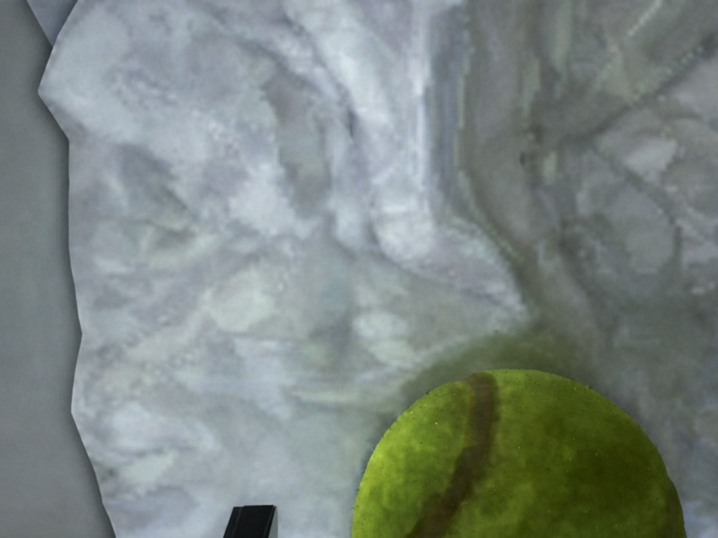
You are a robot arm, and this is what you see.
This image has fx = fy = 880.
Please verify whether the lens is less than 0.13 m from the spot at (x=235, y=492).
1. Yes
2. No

2

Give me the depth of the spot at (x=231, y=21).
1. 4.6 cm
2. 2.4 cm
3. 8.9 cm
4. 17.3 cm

4

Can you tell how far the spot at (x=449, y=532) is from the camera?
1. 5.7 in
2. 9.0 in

1

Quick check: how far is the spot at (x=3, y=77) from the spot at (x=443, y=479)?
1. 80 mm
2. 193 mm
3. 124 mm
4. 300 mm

3

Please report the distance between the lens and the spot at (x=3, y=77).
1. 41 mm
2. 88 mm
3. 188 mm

3

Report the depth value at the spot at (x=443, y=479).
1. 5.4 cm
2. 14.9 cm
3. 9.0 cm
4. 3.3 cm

2

